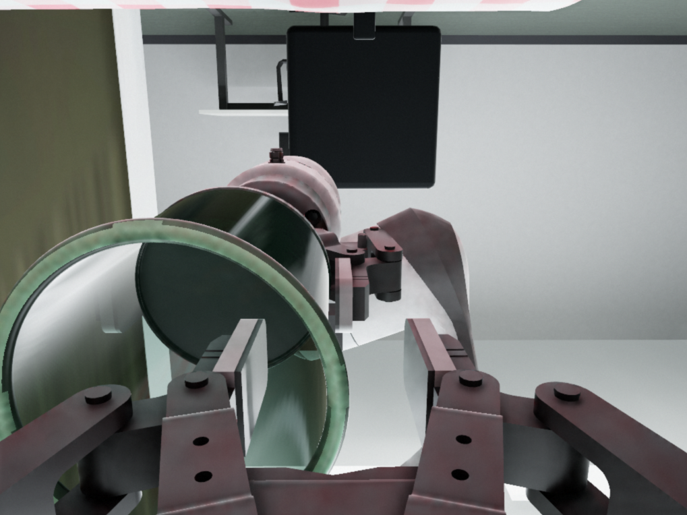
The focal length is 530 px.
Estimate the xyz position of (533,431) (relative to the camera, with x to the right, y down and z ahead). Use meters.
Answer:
(0.038, 0.035, 0.105)

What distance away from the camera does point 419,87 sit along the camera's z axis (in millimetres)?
1512

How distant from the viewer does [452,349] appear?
0.142m

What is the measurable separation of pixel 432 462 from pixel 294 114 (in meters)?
1.525

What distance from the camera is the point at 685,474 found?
0.083 meters

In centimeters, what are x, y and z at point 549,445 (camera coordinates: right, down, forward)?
(4.1, 3.7, 10.5)

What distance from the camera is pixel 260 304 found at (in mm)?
225

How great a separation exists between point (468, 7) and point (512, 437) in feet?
1.511

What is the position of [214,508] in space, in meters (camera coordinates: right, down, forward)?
(-0.016, 0.031, 0.066)

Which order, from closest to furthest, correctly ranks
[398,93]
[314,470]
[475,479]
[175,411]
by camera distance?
[475,479] < [175,411] < [314,470] < [398,93]

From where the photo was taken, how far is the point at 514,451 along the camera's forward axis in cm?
10.8

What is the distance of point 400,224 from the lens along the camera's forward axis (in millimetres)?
440

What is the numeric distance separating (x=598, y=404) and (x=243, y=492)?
0.071 m

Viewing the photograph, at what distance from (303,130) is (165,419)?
1504 millimetres

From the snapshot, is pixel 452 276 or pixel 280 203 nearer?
pixel 280 203

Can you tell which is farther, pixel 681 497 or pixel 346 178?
pixel 346 178

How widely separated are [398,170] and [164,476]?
153.1cm

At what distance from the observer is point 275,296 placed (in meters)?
0.224

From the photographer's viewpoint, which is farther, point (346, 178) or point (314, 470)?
point (346, 178)

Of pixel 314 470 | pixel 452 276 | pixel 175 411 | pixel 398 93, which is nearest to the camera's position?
pixel 175 411

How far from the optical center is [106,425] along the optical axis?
0.100 meters

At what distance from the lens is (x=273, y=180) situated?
309mm
